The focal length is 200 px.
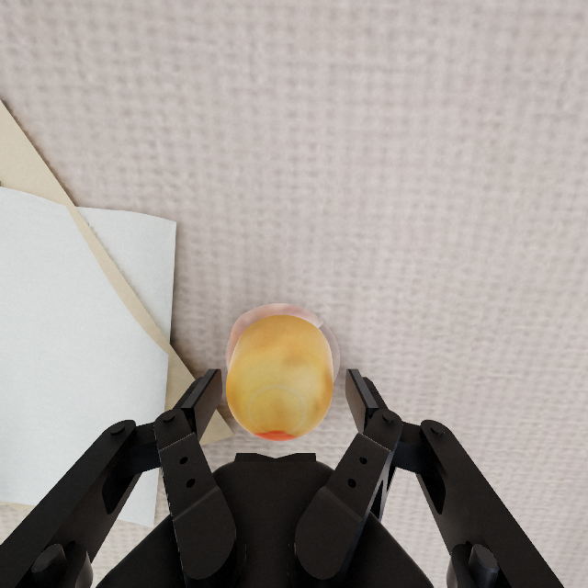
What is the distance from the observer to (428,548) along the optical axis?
20.6cm

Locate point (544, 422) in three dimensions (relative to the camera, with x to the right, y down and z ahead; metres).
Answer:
(0.212, 0.108, 0.170)

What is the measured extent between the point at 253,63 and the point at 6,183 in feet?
0.57

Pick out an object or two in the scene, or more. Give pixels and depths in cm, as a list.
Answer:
- cream paper [18,152]: 12.5 cm
- orange pudding cup [304,361]: 11.1 cm

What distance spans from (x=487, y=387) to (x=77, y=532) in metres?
0.24

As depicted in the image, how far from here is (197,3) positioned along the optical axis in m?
0.11

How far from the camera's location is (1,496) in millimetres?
188

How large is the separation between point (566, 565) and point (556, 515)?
0.08 metres

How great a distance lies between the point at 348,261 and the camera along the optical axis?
141mm

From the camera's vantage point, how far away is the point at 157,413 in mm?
164

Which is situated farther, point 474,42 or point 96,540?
point 474,42

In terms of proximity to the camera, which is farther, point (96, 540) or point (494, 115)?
point (494, 115)

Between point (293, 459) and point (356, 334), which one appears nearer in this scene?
point (293, 459)

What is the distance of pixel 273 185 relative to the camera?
0.13 meters

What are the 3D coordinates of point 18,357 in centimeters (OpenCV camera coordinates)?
(-21.3, 4.9, 15.6)

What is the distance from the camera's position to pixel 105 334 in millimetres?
151

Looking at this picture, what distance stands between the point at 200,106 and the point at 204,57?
2.4 centimetres

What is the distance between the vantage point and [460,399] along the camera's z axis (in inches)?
6.53
